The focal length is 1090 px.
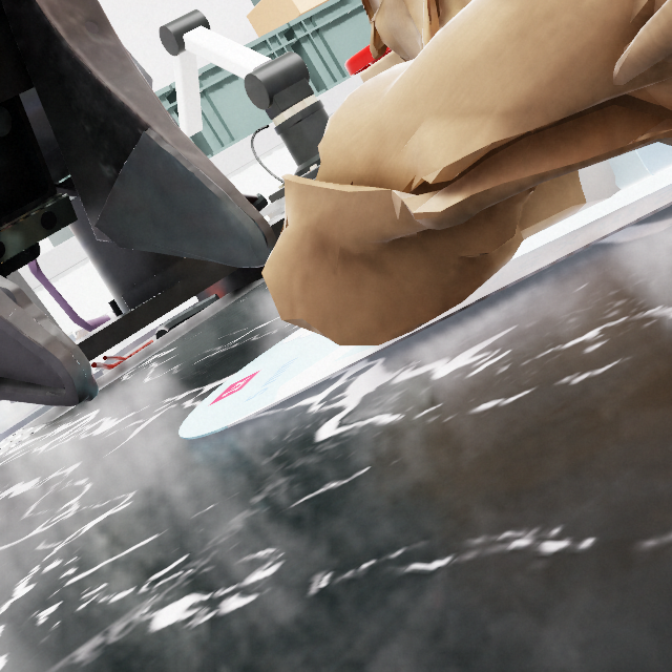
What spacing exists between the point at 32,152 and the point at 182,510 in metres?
0.197

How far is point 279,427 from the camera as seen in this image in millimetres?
189

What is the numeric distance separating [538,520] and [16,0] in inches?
10.05

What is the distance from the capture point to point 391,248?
171 millimetres

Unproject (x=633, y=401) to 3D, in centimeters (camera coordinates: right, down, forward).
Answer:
(2.9, 0.6, 10.6)

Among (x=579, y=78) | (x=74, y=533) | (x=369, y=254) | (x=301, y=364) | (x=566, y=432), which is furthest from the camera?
(x=301, y=364)

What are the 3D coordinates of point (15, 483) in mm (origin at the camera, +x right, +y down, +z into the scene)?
(-98, 45, 334)

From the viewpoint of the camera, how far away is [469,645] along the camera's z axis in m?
0.080

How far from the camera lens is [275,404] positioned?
0.670 feet

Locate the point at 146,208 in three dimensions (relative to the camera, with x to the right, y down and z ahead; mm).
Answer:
(-54, -36, 310)

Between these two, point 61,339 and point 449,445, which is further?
point 61,339

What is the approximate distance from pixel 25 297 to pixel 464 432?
0.149 m

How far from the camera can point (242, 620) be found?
0.367 feet

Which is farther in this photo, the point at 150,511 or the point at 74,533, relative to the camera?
the point at 74,533

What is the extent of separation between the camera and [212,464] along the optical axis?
0.192 meters

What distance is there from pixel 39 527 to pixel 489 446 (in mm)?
144

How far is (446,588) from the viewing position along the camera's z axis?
0.091m

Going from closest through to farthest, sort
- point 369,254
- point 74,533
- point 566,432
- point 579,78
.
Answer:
point 566,432 < point 579,78 < point 369,254 < point 74,533

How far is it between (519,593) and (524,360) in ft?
0.202

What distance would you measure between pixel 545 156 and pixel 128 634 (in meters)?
0.083

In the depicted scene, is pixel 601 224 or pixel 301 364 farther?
pixel 301 364

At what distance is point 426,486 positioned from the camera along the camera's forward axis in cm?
11.8

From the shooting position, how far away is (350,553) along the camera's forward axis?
4.40 inches
